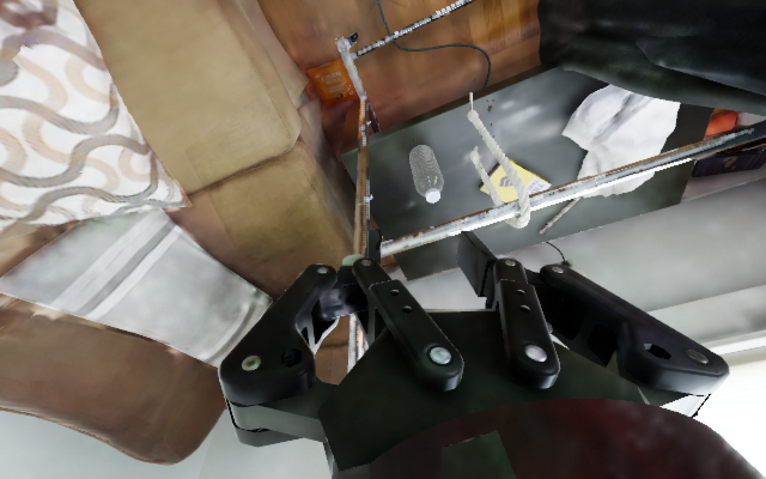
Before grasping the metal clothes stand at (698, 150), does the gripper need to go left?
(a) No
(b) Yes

(a)

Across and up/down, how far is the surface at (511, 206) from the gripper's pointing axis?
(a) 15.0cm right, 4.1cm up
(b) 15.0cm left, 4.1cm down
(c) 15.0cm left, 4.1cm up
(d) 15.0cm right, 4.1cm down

(d)

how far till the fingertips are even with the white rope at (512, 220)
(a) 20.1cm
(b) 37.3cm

(a)

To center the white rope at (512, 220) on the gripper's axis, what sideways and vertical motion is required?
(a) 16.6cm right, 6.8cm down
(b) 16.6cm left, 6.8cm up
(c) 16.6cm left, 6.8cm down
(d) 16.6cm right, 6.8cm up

(a)

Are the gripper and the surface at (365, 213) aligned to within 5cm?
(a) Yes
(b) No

(b)

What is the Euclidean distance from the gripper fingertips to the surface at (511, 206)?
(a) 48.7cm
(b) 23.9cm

(b)

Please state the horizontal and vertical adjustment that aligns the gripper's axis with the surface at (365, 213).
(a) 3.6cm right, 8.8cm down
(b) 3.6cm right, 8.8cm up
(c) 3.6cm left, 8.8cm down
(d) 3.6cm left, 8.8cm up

(c)

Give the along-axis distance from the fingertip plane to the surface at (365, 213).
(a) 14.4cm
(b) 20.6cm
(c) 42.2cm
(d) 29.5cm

(d)

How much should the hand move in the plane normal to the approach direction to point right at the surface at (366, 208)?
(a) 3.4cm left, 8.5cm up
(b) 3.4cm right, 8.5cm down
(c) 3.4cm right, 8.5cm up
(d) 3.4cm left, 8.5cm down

(d)

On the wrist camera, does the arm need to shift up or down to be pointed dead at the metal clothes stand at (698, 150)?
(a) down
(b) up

(b)

